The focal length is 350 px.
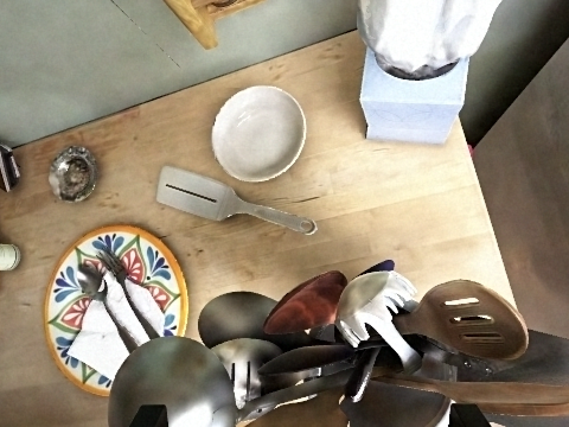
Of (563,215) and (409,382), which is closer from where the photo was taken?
(409,382)

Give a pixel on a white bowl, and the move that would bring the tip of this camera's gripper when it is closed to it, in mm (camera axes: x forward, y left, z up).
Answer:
[255,128], offset (440, 53, 198)

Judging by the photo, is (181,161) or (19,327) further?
(19,327)

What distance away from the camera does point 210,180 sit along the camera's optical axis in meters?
0.574

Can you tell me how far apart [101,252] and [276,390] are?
43.5cm

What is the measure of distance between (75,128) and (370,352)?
640 mm

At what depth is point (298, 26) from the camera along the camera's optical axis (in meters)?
0.520

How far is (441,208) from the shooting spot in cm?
47.9

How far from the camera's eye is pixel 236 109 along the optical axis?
0.543m

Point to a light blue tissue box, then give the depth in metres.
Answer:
(419, 110), 0.392 metres

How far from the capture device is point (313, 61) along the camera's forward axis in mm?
556

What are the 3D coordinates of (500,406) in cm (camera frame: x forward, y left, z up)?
(18.3, -11.5, -10.3)

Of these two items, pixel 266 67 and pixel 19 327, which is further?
pixel 19 327

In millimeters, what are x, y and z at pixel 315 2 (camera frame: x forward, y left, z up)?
(481, -44, 289)

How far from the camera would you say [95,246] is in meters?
0.601

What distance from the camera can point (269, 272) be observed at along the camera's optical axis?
532 millimetres

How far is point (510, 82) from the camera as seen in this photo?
2.828ft

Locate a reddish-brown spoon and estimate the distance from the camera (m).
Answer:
[309, 304], 0.256 m

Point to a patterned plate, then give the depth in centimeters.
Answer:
(71, 303), 60.6 centimeters

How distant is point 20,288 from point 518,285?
119.0 cm

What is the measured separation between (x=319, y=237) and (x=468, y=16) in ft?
1.046
